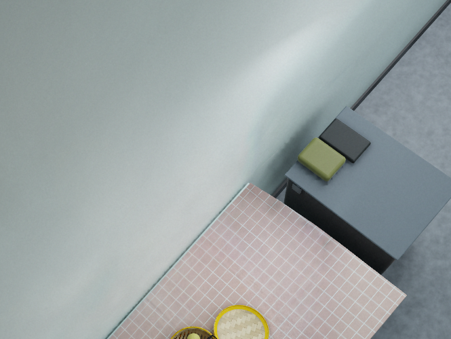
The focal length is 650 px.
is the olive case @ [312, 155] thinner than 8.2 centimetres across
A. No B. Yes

A. No

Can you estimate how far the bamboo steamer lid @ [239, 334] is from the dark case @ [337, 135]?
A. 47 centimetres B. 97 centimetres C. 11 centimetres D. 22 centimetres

B. 97 centimetres

